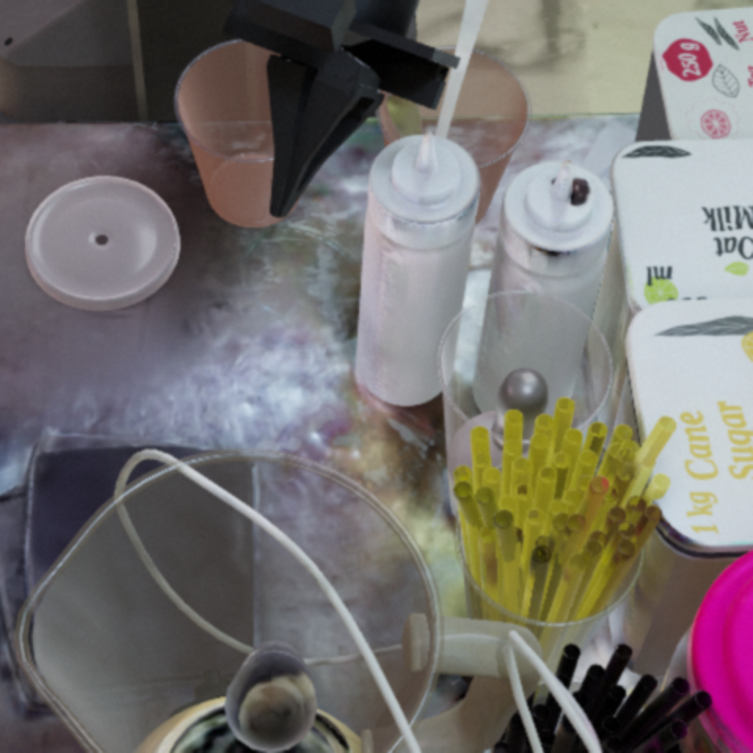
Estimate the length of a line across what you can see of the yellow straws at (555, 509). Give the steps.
Physical size ≈ 10.3 cm
Edge pixels: (453, 490), (655, 528)
Size in the image = sqrt((655 - 453)^2 + (528 - 490)^2) = 206 px
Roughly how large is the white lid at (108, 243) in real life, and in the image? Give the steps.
Physical size ≈ 9.9 cm
Edge pixels: (25, 243), (180, 243)
Size in the image = 180 - 25 = 155 px
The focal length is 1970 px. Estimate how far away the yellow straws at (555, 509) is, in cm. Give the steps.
Distance = focal length * physical size / size in the image = 1970 * 10.3 / 206 = 98.5 cm
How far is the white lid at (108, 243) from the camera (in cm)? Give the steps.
Distance = focal length * physical size / size in the image = 1970 * 9.9 / 155 = 125.8 cm
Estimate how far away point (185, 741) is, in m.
0.905
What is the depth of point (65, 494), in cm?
116.3
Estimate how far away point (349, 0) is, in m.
0.848
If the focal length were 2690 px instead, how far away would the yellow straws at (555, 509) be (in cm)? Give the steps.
Distance = focal length * physical size / size in the image = 2690 * 10.3 / 206 = 134.5 cm
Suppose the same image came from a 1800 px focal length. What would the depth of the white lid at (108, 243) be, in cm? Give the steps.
Distance = focal length * physical size / size in the image = 1800 * 9.9 / 155 = 115.0 cm
